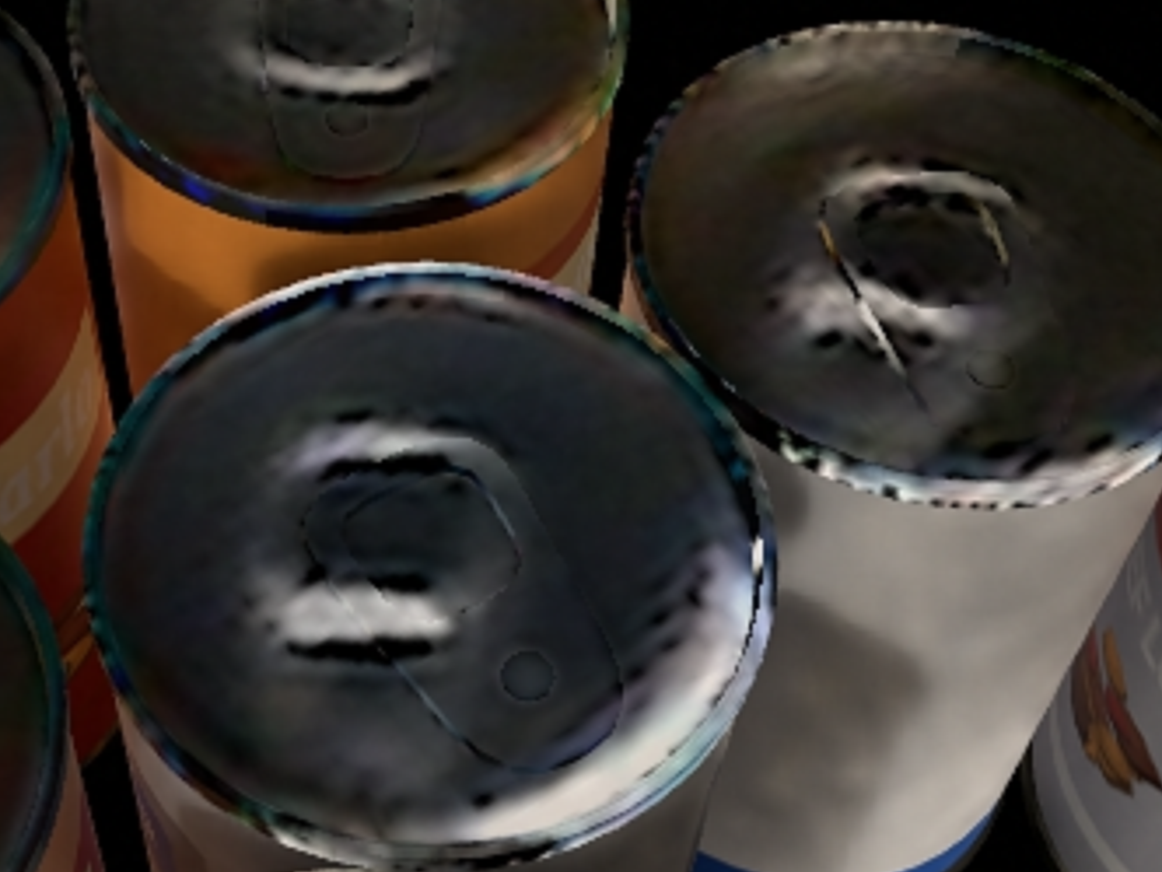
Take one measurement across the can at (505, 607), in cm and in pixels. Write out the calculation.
Actual size ≈ 5.2 cm
Edge pixels: (84, 572), (769, 630)
Size in the image = √((769 - 84)² + (630 - 572)²) = 687 px
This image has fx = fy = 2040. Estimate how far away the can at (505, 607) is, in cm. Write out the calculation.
Distance = focal length · actual size / size in the image = 2040 · 5.2 / 687 = 15.4 cm
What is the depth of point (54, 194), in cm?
17.8
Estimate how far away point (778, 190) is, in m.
0.183
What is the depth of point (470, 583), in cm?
15.7
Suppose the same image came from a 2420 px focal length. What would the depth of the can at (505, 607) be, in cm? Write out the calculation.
Distance = focal length · actual size / size in the image = 2420 · 5.2 / 687 = 18.3 cm
